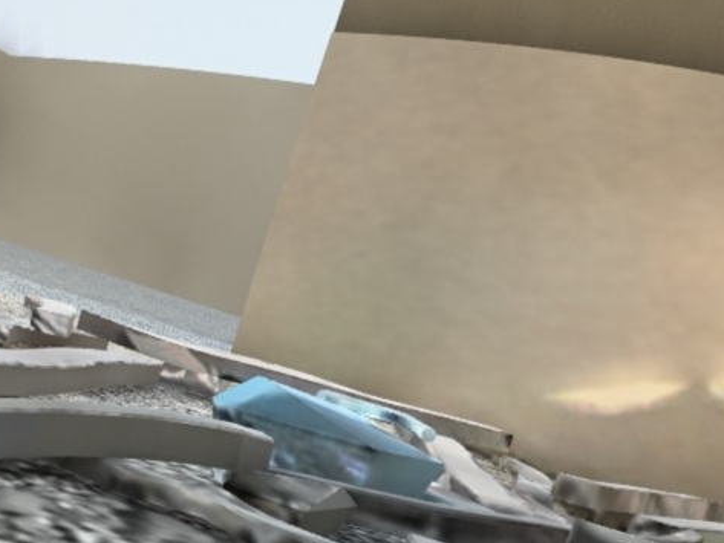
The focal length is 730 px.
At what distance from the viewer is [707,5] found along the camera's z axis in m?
0.906

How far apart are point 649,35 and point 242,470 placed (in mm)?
863

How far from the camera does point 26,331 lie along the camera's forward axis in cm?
66.1

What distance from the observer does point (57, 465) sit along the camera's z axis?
305 mm

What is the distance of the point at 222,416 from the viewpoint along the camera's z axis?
39.0 cm

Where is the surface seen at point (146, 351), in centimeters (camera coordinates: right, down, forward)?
(-21.1, 7.7, 69.1)

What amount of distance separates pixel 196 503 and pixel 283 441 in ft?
0.304

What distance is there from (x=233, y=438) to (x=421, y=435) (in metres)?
0.115

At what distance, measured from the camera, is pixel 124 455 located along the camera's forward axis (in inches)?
12.20

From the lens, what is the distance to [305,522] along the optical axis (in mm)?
321

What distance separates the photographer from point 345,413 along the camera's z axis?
0.411 metres

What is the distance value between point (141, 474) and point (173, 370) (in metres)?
0.413

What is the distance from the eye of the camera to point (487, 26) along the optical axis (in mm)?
1055

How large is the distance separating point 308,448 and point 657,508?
384 millimetres

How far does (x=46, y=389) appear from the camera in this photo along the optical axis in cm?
46.4

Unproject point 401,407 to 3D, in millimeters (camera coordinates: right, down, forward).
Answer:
(43, 144, 764)

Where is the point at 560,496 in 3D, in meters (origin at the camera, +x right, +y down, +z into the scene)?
(0.163, 0.180, 0.559)
